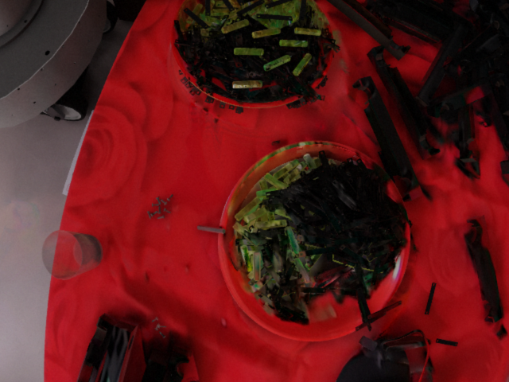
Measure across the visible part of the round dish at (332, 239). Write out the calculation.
Actual span: about 26.6 cm
Edges: (301, 340), (326, 141)
Span in pixels = sqrt((326 - 301)^2 + (340 - 141)^2) = 201 px
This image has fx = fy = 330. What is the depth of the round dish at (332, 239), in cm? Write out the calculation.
Distance = focal length * actual span / span in pixels = 330 * 26.6 / 201 = 43.7 cm
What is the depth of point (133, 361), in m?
0.360
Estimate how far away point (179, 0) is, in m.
0.436
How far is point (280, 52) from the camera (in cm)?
41.1
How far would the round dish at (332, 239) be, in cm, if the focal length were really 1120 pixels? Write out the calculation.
Distance = focal length * actual span / span in pixels = 1120 * 26.6 / 201 = 148.2 cm
